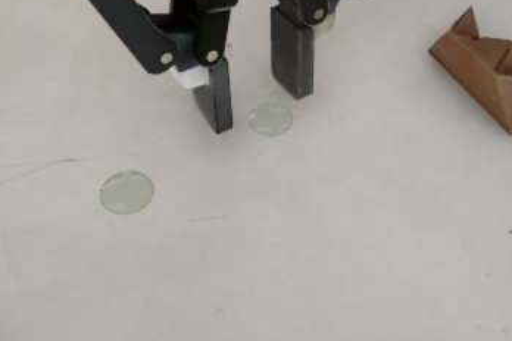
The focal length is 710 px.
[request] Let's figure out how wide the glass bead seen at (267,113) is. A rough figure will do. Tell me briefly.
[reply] Maybe 2 cm.
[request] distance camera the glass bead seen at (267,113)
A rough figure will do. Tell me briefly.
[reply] About 30 cm.
